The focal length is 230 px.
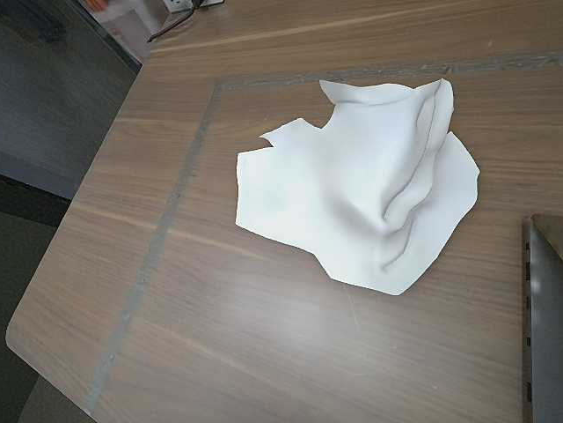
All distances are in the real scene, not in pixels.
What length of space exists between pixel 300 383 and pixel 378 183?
0.595 ft

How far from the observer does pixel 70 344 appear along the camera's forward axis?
0.270 meters

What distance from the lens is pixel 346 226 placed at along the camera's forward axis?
0.660 ft

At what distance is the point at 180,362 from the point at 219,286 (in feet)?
0.280

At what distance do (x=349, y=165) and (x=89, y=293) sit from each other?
36.7cm

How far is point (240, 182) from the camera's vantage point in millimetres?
269

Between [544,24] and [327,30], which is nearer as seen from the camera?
[544,24]

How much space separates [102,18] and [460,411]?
2.867 feet

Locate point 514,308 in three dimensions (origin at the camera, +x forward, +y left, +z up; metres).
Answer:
(0.186, -0.173, -0.073)

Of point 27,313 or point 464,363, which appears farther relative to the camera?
point 27,313

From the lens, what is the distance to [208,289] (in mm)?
249

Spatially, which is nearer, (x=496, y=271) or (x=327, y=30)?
(x=496, y=271)

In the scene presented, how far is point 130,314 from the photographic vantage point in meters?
0.263

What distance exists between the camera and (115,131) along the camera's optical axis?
39.3cm

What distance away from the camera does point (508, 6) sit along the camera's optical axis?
27.2 cm

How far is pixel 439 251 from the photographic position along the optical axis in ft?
0.657

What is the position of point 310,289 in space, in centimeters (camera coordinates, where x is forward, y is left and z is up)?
(22.4, -2.7, -7.6)
